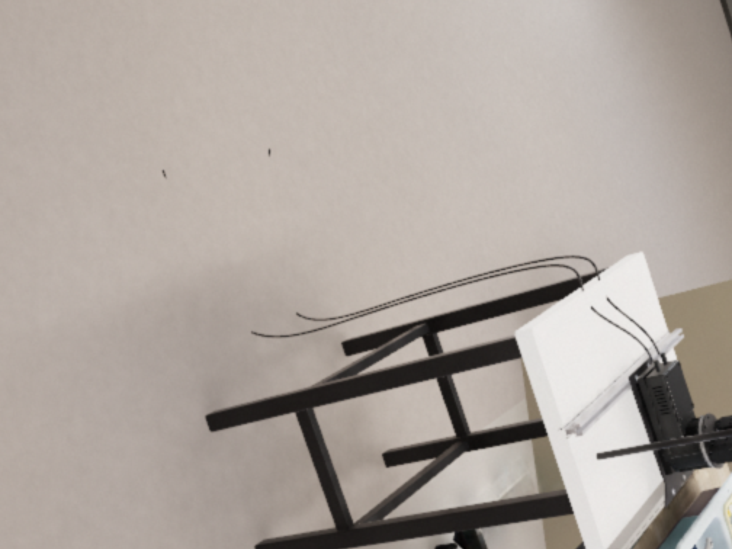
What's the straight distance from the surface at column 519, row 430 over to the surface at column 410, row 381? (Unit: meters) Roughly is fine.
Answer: approx. 0.6 m
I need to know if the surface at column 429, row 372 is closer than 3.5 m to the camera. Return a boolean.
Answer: true
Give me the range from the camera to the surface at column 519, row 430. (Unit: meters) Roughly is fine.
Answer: approx. 2.6 m
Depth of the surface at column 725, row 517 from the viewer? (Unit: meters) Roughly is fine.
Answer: approx. 2.2 m
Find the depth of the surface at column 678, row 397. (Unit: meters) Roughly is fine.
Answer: approx. 2.1 m
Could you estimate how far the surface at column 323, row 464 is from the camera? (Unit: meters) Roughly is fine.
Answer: approx. 2.2 m
